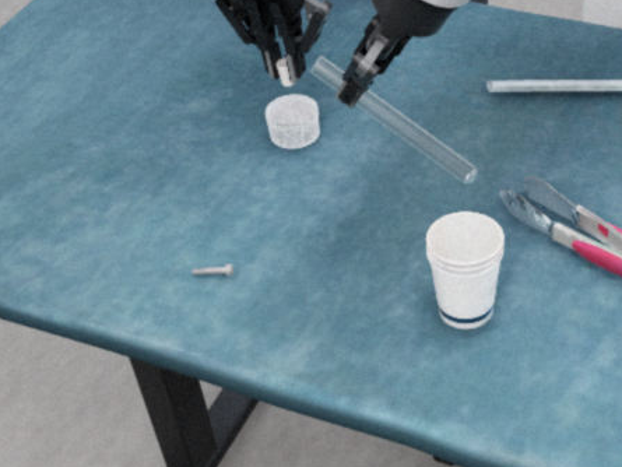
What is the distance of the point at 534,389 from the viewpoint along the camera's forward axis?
100.7cm

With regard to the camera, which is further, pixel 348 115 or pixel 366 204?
pixel 348 115

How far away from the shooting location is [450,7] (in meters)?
0.98

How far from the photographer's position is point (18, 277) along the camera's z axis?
1.20m

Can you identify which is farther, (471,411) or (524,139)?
(524,139)

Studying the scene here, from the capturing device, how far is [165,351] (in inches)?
43.28

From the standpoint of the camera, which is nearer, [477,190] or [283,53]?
[477,190]

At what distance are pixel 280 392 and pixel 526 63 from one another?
59.1cm

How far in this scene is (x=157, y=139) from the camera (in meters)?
1.36

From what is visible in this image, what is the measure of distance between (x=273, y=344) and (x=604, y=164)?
1.437ft

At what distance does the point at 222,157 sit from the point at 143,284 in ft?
0.72

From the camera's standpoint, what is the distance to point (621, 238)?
3.651 ft

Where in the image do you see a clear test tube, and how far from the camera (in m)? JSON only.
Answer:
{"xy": [461, 172], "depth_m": 1.125}

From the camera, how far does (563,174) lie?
1.23m

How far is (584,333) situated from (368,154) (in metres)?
0.37

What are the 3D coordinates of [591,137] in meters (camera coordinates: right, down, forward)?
(0.324, -0.110, 1.278)

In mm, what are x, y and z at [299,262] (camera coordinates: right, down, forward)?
(-12, 30, 1173)

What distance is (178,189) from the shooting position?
4.224ft
